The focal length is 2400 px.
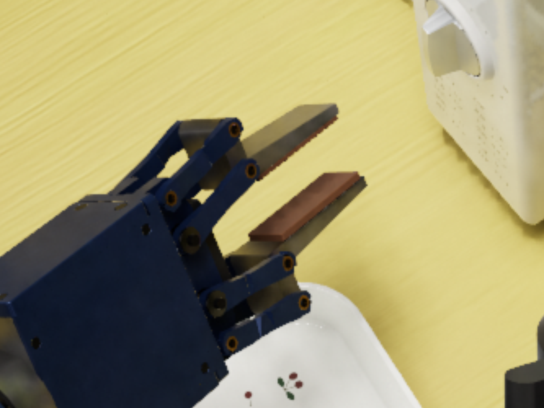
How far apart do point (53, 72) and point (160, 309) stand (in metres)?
0.301

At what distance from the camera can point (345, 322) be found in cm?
107.9

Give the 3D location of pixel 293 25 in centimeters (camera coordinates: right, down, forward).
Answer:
(1.0, -8.8, 117.7)

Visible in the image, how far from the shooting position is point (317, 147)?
1.142 m

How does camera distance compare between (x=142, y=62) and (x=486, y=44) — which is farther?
(x=142, y=62)

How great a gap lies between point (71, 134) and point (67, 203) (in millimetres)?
38

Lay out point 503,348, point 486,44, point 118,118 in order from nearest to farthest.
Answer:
point 486,44 < point 503,348 < point 118,118

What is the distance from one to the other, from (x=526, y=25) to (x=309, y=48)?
241 millimetres

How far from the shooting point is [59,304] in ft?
2.855

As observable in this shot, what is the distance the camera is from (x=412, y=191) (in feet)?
3.688

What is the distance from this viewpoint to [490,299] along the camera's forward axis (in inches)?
42.99

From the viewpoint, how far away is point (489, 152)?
3.508 feet

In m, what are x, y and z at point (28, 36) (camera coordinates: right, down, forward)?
(-0.120, -0.083, 1.192)

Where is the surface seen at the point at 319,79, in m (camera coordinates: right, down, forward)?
(0.023, -0.061, 1.160)

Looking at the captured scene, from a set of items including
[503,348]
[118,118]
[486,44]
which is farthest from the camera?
[118,118]

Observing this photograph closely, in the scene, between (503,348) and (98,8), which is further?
(98,8)

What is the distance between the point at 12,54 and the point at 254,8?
0.121 metres

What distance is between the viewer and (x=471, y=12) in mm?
975

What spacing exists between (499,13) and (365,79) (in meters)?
0.218

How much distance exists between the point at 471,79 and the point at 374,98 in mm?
128

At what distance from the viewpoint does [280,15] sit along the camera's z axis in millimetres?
1181

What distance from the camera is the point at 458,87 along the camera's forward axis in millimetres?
1054
